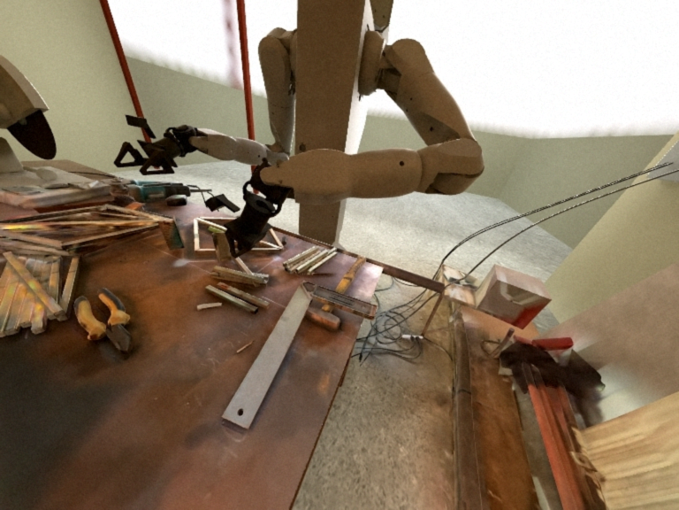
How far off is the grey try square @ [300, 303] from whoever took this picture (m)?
0.469m
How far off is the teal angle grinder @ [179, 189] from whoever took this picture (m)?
0.944m
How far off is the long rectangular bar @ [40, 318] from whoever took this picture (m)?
0.371m
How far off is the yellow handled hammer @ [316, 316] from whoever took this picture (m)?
0.451m
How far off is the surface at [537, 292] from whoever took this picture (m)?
0.909m
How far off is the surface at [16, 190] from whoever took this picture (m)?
0.710m
